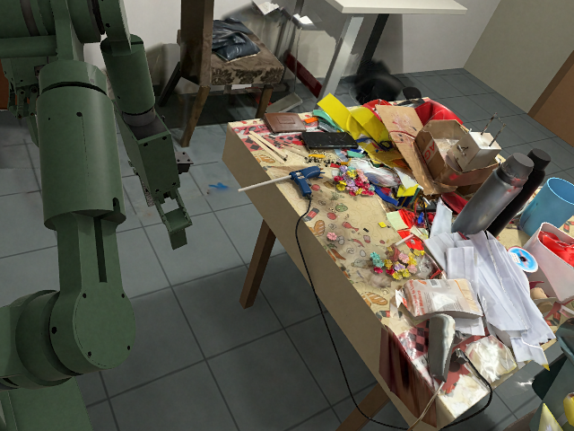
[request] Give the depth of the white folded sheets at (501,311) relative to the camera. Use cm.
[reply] 88.7 cm
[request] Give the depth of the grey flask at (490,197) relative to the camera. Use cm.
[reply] 99.0 cm
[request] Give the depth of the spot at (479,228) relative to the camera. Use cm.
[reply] 104.4 cm
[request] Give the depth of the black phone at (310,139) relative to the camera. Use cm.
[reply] 122.2 cm
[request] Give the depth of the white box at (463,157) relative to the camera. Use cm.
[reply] 116.4 cm
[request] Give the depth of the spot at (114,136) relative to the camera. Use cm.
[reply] 38.1 cm
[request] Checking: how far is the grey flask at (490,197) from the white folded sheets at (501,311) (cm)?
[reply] 25.9 cm
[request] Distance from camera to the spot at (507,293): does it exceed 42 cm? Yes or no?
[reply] yes
